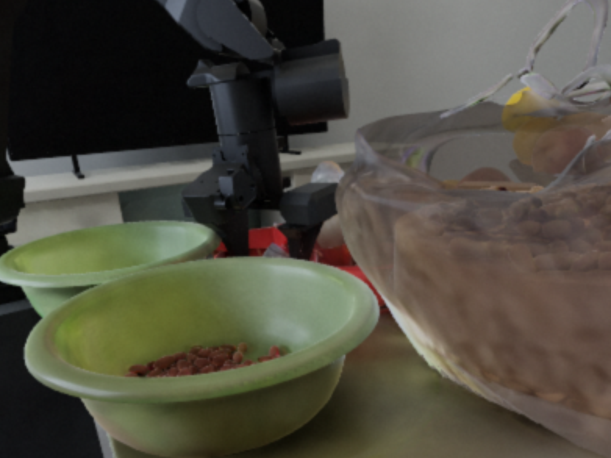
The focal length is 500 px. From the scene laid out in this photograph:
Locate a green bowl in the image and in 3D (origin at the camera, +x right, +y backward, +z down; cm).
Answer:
[94,352], at (-16.3, -36.9, 9.8)

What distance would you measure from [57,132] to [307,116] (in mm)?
1528

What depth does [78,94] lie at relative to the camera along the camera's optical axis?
176.4 centimetres

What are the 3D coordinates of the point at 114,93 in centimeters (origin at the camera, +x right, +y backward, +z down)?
(-66.2, -181.8, -44.3)

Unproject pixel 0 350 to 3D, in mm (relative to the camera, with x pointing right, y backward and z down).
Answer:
(-369, -577, 152)

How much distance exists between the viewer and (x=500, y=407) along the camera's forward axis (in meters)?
0.34

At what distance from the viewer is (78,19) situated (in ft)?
5.70

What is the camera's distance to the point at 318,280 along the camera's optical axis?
41.7 cm

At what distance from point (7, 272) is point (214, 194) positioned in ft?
0.71

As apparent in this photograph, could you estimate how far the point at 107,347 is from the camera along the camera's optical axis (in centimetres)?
38.4

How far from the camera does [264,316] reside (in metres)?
0.45

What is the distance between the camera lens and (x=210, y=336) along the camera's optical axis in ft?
1.47

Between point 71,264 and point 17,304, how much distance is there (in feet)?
0.27

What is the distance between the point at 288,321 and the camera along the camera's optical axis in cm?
44.0
